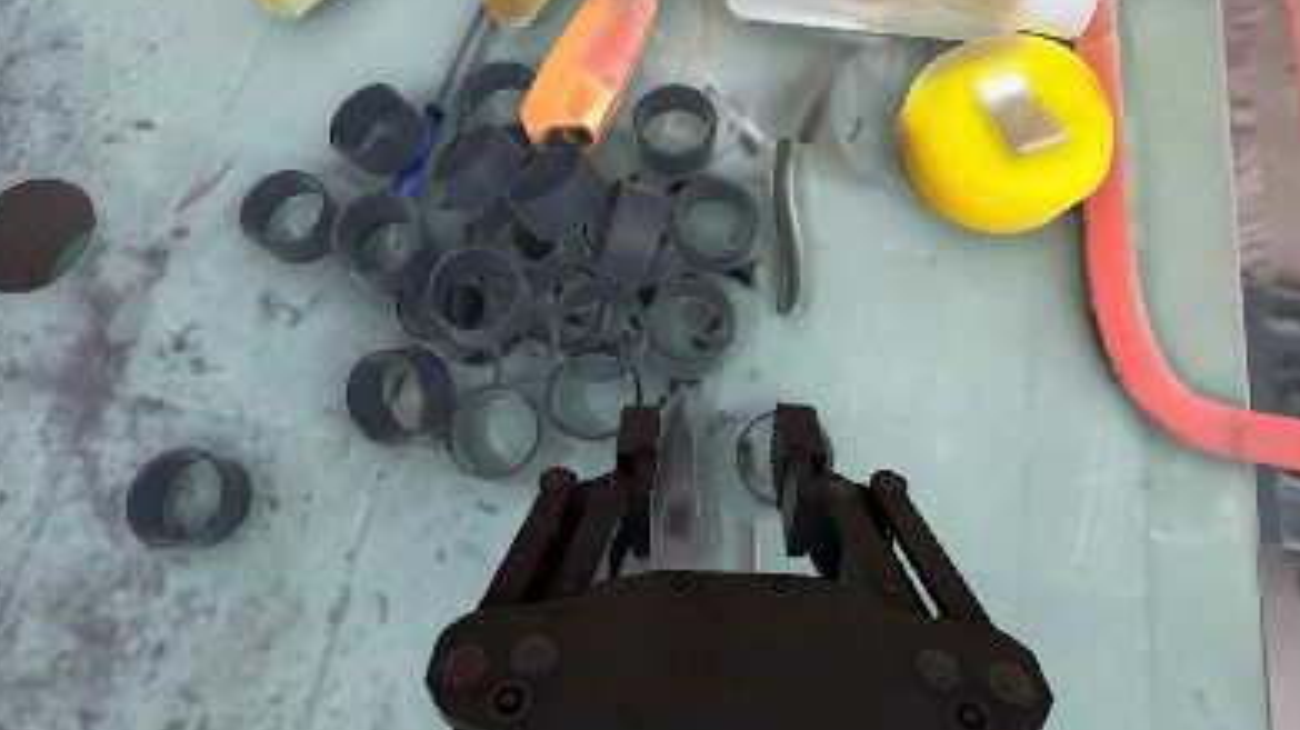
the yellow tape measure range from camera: 10 in
